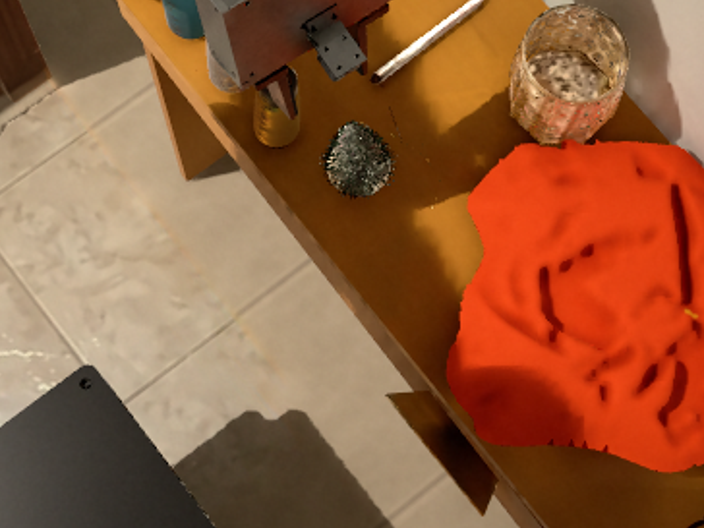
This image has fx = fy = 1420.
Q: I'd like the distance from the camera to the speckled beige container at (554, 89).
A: 125.4 centimeters.
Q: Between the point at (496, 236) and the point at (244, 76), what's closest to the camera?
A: The point at (244, 76) is closer.
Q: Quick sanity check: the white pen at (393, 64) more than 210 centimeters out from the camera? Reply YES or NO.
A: NO
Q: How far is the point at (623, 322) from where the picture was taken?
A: That's 114.9 centimeters.
